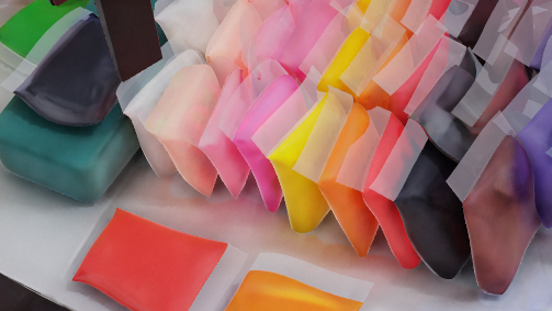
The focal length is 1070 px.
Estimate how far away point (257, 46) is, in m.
0.552
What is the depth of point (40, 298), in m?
1.447
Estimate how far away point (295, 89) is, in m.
0.546
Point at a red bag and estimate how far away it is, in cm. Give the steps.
Pixel: (189, 274)
Endpoints: (100, 234), (219, 301)
Size in pixels = √((219 − 100)² + (301 − 234)²) = 137 px
Physical size ≈ 7.1 cm
Depth = focal length × physical size / size in pixels = 1070 × 7.1 / 137 = 55.5 cm
